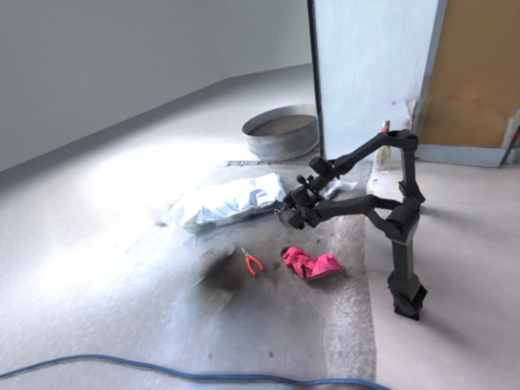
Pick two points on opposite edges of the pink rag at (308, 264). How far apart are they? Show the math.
Actual size: about 23.1 cm
Edge pixels: (284, 260), (339, 271)
Size in pixels = sqrt((339 - 284)^2 + (271 - 260)^2) = 56 px
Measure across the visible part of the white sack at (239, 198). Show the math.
Actual size: about 63.3 cm
Edge pixels: (183, 216), (281, 186)
Size in pixels = sqrt((281 - 183)^2 + (216 - 186)^2) = 102 px
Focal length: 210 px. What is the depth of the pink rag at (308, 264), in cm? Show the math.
Depth = focal length * actual size / size in pixels = 210 * 23.1 / 56 = 86.6 cm
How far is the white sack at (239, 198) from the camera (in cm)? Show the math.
Depth = focal length * actual size / size in pixels = 210 * 63.3 / 102 = 130.3 cm
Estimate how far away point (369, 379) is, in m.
0.571
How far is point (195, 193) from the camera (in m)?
1.457
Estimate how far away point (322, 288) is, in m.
0.845
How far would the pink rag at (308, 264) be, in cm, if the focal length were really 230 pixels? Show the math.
Depth = focal length * actual size / size in pixels = 230 * 23.1 / 56 = 94.9 cm
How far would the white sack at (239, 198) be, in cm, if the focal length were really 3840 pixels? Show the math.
Depth = focal length * actual size / size in pixels = 3840 * 63.3 / 102 = 2383.1 cm
